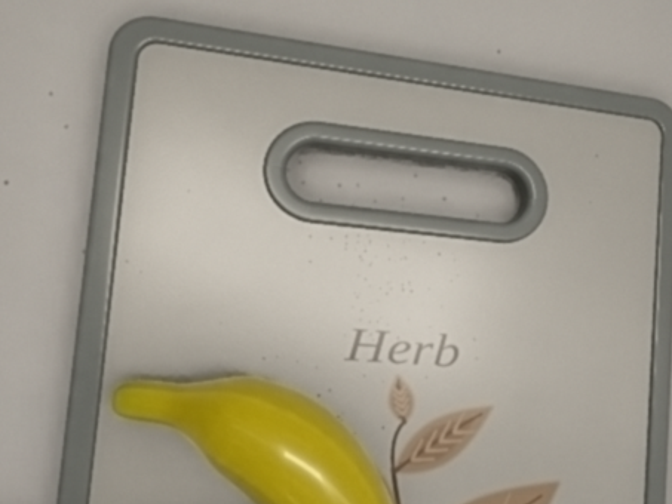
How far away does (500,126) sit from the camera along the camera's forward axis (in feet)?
0.79

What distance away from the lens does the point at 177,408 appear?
0.18 meters

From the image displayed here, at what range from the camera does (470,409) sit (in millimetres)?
229

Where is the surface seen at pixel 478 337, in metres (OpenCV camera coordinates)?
(0.056, 0.034, 0.232)

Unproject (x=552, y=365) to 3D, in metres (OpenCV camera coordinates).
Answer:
(0.087, 0.045, 0.235)

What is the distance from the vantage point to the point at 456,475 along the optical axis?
0.743 feet

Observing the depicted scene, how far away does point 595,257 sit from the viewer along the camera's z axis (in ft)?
0.79

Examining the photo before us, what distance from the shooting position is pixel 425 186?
24.4 centimetres

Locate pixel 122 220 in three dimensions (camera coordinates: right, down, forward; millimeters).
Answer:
(-72, -10, 218)

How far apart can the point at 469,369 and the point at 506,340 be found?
0.74 inches

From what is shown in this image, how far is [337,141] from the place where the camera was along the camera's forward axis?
0.751ft

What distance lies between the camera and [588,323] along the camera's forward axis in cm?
23.8

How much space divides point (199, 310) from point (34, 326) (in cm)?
5.7

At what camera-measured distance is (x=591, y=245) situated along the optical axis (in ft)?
0.79
